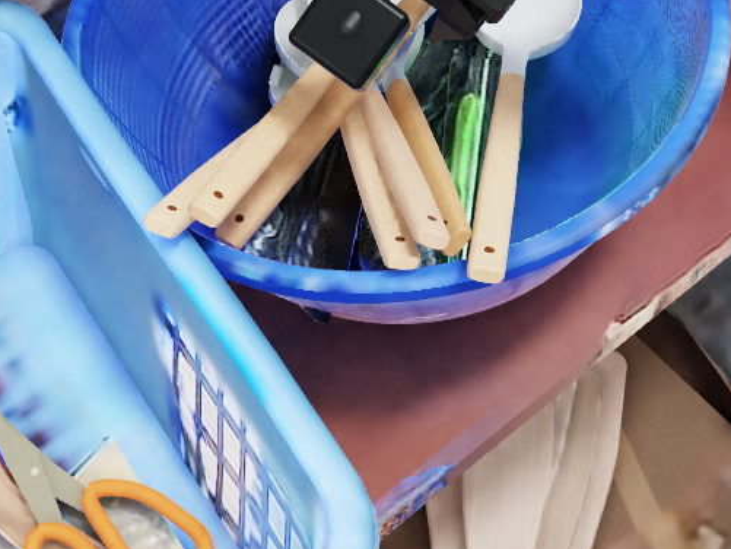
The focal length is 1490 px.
Check whether the spot at (130, 206) lies at a greater depth than the spot at (537, 430). (yes/no)
Answer: no
How far does the wooden utensils seen at (509, 479) lie from the point of view of this shot? In mm, please.
Answer: 1152 millimetres
In this photo, does the spot at (115, 189) lie less than 400 millimetres from the point the shot was taken from? (yes/no)
Answer: no
